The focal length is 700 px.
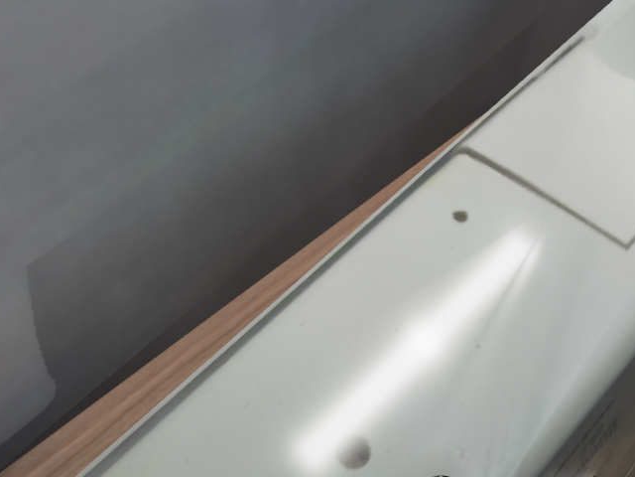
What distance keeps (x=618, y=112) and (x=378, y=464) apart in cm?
14.7

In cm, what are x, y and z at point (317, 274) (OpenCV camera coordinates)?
(0.0, 1.0, 19.6)

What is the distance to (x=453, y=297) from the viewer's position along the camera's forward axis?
191 millimetres

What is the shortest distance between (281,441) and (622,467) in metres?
0.115

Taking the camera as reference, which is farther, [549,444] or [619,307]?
[619,307]

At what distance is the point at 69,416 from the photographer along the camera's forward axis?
2.032ft

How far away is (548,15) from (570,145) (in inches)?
33.66

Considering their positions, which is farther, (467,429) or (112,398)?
(112,398)

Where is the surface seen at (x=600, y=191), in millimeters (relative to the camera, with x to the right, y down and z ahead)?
(86, -14, 214)

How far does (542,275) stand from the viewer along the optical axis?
7.69 inches

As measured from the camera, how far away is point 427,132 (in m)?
0.891

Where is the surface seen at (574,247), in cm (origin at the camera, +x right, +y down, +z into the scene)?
(7.3, 0.3, 20.1)

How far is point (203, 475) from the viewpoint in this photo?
6.35 inches

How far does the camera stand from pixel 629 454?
0.217 meters

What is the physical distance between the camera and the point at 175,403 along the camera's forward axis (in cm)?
17.2

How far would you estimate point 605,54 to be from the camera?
25.5cm

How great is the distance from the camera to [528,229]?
205mm

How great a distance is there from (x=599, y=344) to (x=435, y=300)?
0.043 metres

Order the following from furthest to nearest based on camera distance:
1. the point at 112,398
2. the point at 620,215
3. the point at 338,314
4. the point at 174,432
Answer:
the point at 112,398 → the point at 620,215 → the point at 338,314 → the point at 174,432

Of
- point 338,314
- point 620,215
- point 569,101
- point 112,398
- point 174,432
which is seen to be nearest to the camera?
point 174,432

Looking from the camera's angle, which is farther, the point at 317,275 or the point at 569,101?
the point at 569,101

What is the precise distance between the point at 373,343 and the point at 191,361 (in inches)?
12.40
